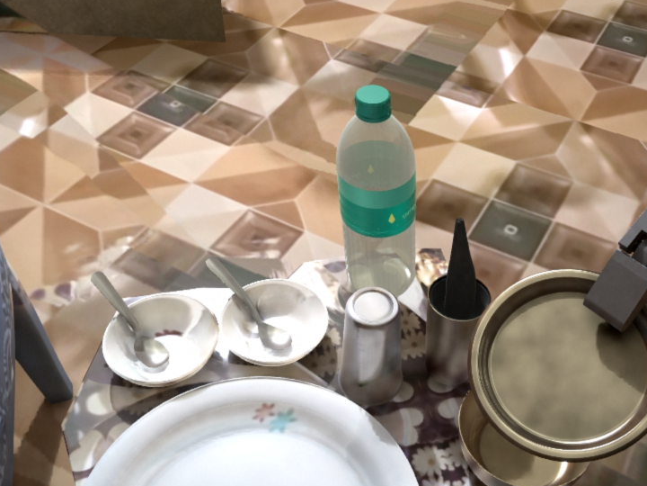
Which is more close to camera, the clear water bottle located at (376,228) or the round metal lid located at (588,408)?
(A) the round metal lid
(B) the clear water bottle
(A)

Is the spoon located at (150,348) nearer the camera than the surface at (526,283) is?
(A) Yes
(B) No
(B)

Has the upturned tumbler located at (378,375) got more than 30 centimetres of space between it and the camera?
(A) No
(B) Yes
(B)

